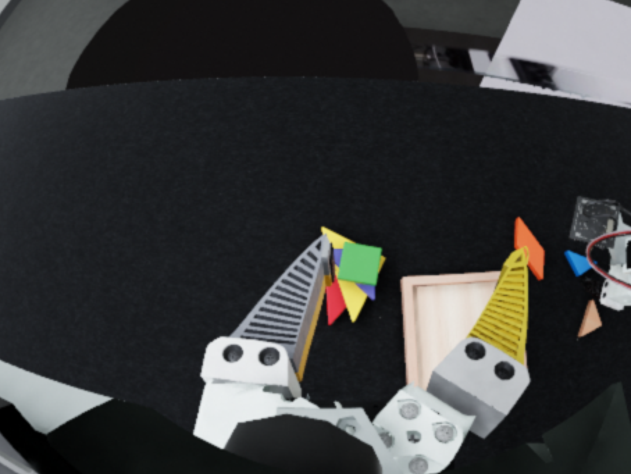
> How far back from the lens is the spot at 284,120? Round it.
17 inches.
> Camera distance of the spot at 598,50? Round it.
23 inches.
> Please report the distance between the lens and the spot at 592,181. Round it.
15 inches.
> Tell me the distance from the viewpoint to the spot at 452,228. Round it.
15 inches.
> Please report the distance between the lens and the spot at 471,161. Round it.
16 inches.
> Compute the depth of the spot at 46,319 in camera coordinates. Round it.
14 inches.
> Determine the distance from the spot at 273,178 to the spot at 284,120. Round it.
3 inches.
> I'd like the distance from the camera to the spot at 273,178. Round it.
16 inches.
